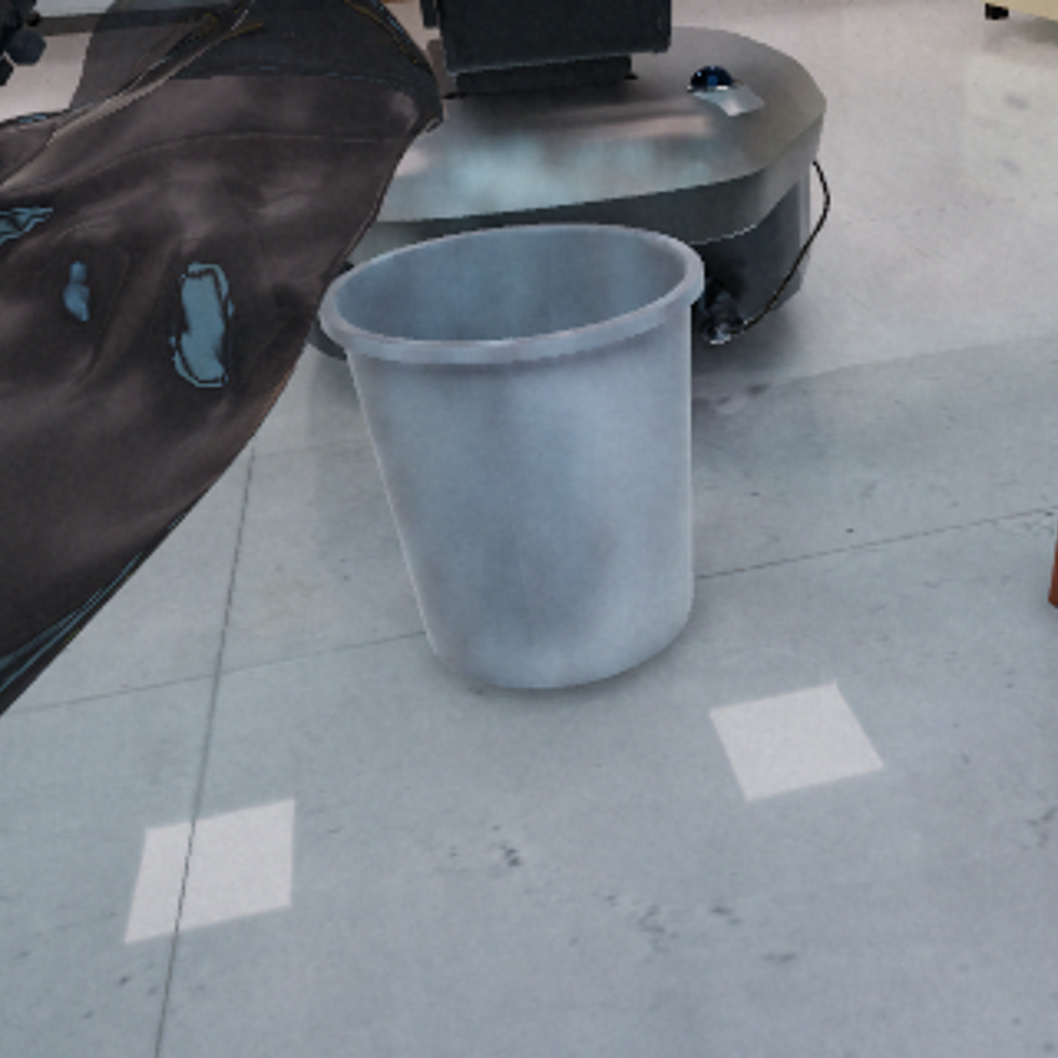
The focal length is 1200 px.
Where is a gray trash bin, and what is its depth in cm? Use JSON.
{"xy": [494, 358], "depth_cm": 62.6}
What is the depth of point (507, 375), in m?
0.641
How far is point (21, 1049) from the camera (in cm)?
55.2
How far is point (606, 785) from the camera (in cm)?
68.0
